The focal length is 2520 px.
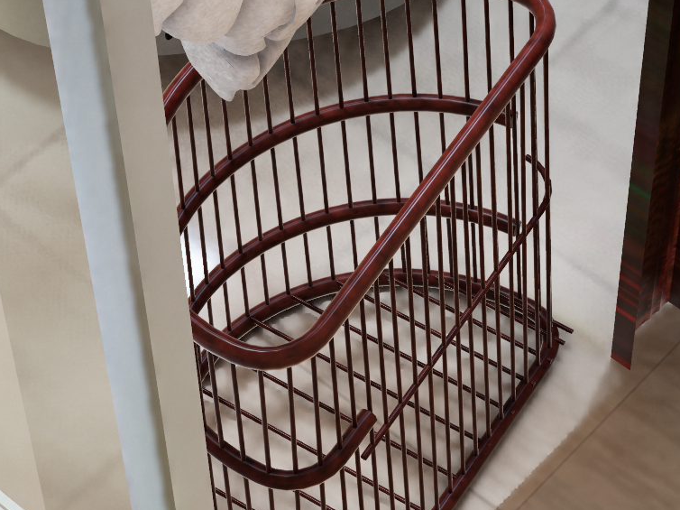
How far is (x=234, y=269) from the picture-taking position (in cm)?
218.0

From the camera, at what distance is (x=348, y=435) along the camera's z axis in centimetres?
189.9

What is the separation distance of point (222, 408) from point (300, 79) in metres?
0.385

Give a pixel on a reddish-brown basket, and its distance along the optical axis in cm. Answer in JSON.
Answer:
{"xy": [323, 336], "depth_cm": 176.9}

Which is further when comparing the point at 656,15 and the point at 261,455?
the point at 261,455

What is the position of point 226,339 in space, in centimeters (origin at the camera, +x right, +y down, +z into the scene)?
(-8.0, 6.0, 177.3)

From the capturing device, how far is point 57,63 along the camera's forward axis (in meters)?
1.317

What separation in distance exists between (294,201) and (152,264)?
932mm

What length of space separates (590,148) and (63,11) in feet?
3.872

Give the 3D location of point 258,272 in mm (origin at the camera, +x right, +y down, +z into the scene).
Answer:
(-75, 16, 2313)

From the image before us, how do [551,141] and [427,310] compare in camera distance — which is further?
[551,141]

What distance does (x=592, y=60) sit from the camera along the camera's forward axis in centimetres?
245.4

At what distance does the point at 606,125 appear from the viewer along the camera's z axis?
2.406m

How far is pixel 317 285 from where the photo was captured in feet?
7.487

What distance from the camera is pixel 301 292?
7.476 ft

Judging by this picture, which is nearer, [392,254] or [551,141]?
[392,254]

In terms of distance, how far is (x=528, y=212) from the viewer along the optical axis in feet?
7.697

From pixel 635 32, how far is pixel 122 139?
4.016 ft
